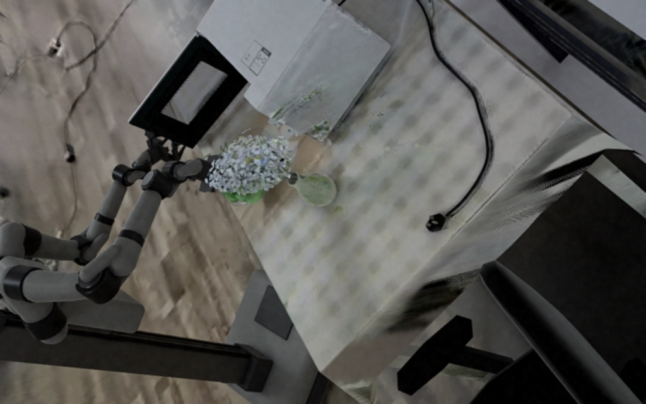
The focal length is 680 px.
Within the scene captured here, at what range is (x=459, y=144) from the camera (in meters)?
1.56

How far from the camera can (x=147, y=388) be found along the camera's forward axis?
328.9 centimetres

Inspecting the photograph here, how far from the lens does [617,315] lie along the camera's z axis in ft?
6.46

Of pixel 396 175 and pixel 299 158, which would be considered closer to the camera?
pixel 396 175

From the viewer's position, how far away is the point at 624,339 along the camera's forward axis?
193.8 centimetres

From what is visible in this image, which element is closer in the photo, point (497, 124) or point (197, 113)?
point (497, 124)

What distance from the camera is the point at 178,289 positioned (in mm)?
3338

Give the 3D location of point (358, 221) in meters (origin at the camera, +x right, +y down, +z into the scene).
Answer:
(0.089, 0.048, 1.692)

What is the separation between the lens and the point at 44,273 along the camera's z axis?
5.410 ft

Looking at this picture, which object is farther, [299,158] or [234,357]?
[234,357]

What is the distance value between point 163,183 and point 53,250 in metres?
0.62

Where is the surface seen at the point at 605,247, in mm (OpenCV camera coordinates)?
(847, 137, 2043)

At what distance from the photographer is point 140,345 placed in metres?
2.14

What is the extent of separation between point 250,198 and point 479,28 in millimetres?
1253

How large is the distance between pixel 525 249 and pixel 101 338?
1.36 metres

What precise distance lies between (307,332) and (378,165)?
0.46 m

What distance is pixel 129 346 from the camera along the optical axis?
211.4 cm
